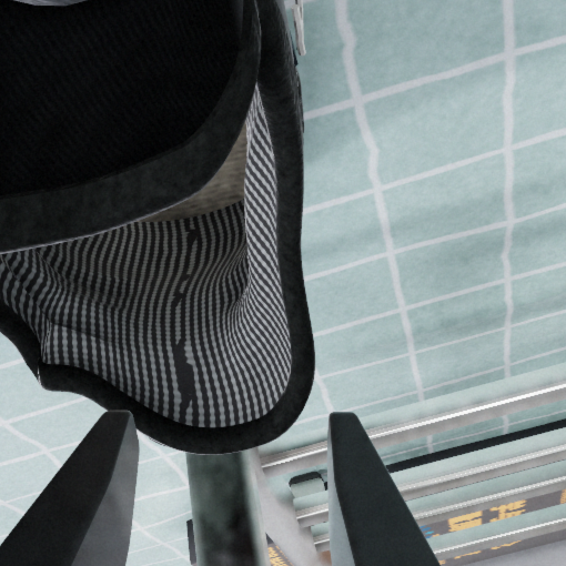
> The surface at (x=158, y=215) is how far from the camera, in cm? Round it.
21 centimetres
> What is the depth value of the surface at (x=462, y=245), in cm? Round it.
28 centimetres
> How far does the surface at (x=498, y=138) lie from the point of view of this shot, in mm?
242 millimetres
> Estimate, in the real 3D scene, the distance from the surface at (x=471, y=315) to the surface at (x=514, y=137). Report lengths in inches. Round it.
4 inches
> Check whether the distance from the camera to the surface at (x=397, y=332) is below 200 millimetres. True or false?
false
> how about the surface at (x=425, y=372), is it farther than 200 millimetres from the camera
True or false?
true
